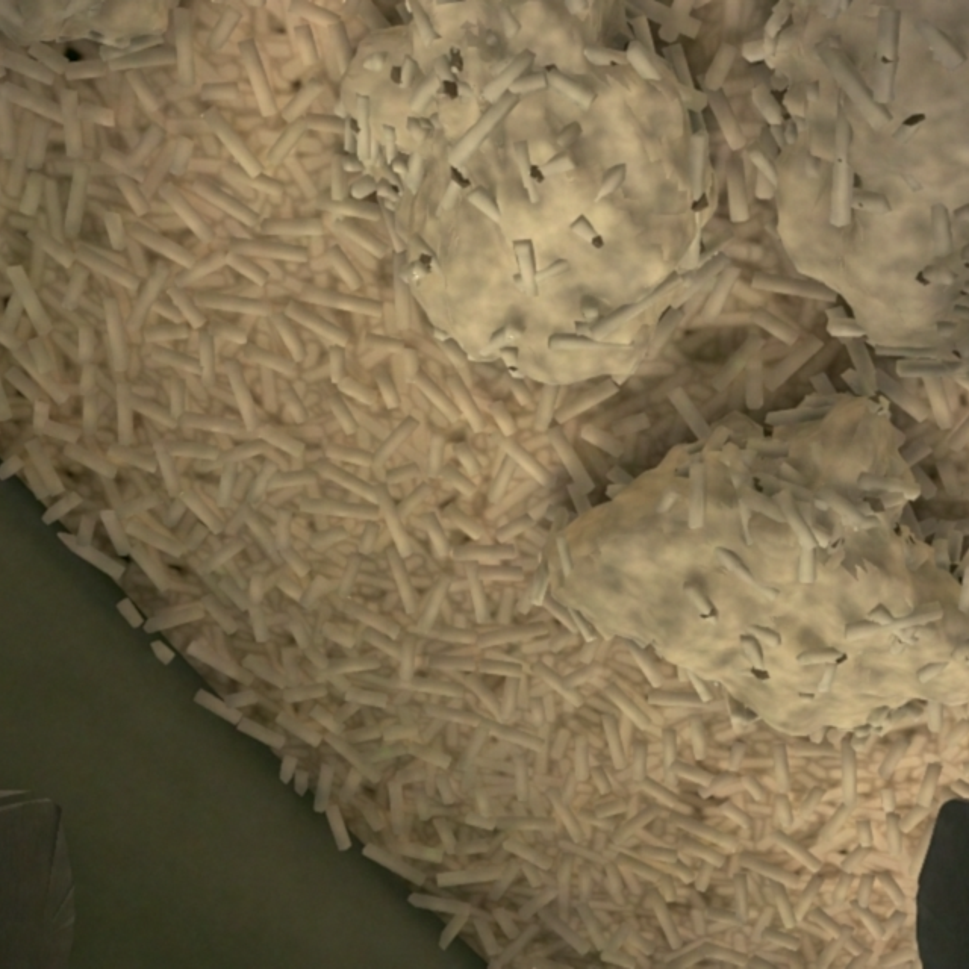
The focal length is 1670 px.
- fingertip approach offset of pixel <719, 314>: 5cm
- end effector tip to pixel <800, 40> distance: 6cm
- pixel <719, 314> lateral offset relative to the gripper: Right 2cm
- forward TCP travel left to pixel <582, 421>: 5cm
